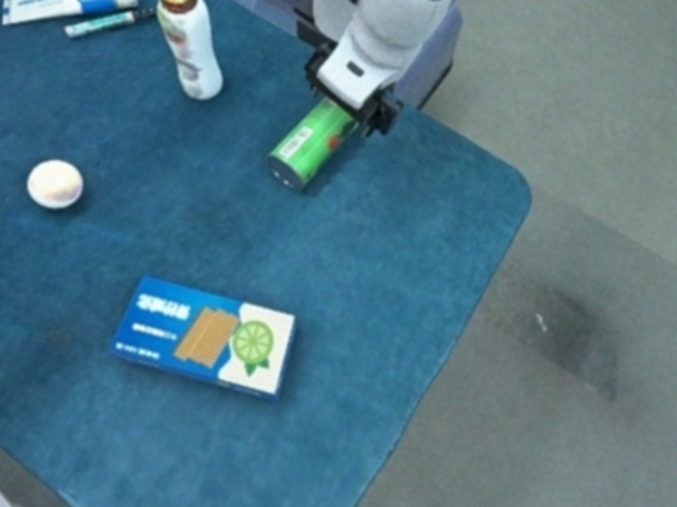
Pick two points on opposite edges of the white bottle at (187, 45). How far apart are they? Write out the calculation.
Actual size ≈ 5.5 cm
Edge pixels: (172, 51), (210, 38)
Apparent size = √((210 - 172)² + (51 - 38)²) = 40 px
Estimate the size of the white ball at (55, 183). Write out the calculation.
Actual size ≈ 6.2 cm
Edge pixels: (55, 160), (55, 207)
Apparent size = 207 - 160 = 47 px
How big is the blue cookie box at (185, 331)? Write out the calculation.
Actual size ≈ 20.0 cm
Edge pixels: (125, 315), (287, 359)
Apparent size = √((287 - 125)² + (359 - 315)²) = 168 px
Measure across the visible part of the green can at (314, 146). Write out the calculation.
Actual size ≈ 6.3 cm
Edge pixels: (295, 128), (327, 158)
Apparent size = √((327 - 295)² + (158 - 128)²) = 44 px
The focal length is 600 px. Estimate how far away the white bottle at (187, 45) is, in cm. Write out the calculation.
Distance = focal length · actual size / apparent size = 600 · 5.5 / 40 = 82.5 cm
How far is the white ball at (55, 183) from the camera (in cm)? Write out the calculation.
Distance = focal length · actual size / apparent size = 600 · 6.2 / 47 = 79.1 cm
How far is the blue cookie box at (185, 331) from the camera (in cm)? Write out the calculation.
Distance = focal length · actual size / apparent size = 600 · 20.0 / 168 = 71.4 cm
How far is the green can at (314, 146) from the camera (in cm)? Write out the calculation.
Distance = focal length · actual size / apparent size = 600 · 6.3 / 44 = 85.9 cm
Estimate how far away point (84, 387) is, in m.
0.726
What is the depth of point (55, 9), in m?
0.961
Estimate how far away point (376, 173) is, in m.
0.925
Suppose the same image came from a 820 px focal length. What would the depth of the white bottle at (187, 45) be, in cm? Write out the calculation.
Distance = focal length · actual size / apparent size = 820 · 5.5 / 40 = 112.8 cm
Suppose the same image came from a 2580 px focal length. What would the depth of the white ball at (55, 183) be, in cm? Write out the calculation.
Distance = focal length · actual size / apparent size = 2580 · 6.2 / 47 = 340.3 cm
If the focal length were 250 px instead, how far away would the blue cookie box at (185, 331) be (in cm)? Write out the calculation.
Distance = focal length · actual size / apparent size = 250 · 20.0 / 168 = 29.8 cm
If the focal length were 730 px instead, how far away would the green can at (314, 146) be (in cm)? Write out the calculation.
Distance = focal length · actual size / apparent size = 730 · 6.3 / 44 = 104.5 cm
